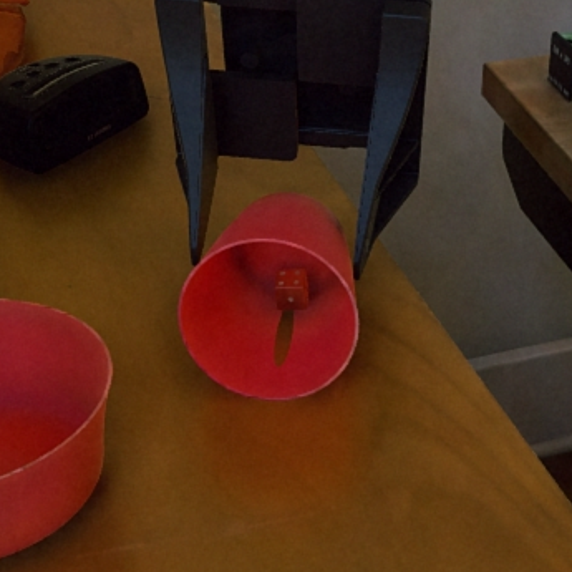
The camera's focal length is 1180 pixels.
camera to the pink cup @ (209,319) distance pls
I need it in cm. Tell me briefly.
From the viewpoint of this photo, the pink cup @ (209,319) is 53.4 cm away.

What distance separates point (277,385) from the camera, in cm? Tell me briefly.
The range from the camera to point (277,385) is 52.2 cm.

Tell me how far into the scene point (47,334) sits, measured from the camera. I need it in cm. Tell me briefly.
Seen from the camera, point (47,334) lies at a depth of 49.7 cm.

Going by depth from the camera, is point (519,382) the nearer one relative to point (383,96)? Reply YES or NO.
NO.

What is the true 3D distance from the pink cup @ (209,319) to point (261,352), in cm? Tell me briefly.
The straight-line distance between the pink cup @ (209,319) and point (261,352) is 2.9 cm.

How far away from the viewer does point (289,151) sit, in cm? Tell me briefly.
Relative to the camera, point (289,151) sits at a depth of 59.8 cm.

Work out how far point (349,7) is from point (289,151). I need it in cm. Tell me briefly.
A straight line from point (349,7) to point (289,151) would be 9.3 cm long.

